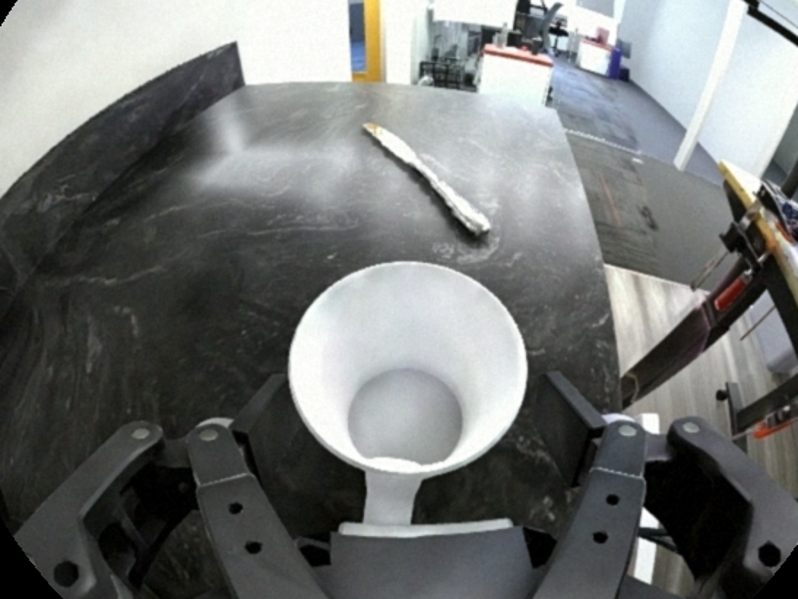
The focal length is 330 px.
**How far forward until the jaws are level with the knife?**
14.6 cm.

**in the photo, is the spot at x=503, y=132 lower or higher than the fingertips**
The spot at x=503, y=132 is higher in the photo.

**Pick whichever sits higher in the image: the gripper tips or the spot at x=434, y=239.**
The spot at x=434, y=239 is higher in the image.

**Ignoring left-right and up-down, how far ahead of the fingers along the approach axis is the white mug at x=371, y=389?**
4.2 cm or so.

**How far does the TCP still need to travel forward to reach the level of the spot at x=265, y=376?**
5.0 cm along the approach axis.

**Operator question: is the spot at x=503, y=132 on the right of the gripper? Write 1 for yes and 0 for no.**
1

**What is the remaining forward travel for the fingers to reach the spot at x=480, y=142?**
Around 26.1 cm forward.

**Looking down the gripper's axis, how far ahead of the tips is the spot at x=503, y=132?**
28.9 cm.

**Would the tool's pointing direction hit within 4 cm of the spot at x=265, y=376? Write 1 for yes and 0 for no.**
0

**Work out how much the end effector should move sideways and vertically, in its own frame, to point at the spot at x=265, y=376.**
Move the gripper 8.6 cm left and 2.4 cm down.

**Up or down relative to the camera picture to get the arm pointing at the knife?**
Move up in the image.

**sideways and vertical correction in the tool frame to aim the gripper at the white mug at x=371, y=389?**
You'd move 2.2 cm left and 2.3 cm down.

